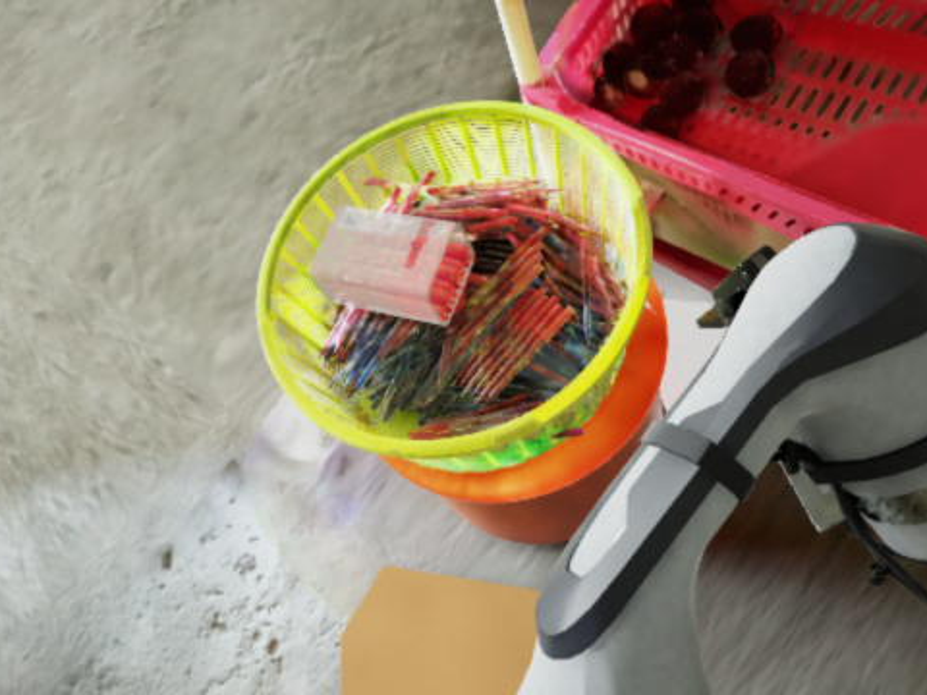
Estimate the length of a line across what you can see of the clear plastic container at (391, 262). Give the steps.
Physical size ≈ 10.8 cm
Edge pixels: (381, 312), (402, 214)
Apparent size = √((402 − 381)² + (312 − 214)²) = 100 px
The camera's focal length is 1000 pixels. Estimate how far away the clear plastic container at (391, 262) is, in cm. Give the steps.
Depth = focal length × physical size / apparent size = 1000 × 10.8 / 100 = 108.0 cm
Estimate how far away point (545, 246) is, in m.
1.117
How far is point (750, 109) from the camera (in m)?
1.194
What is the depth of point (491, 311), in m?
1.074
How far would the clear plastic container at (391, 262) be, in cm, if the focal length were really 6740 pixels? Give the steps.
Depth = focal length × physical size / apparent size = 6740 × 10.8 / 100 = 727.9 cm
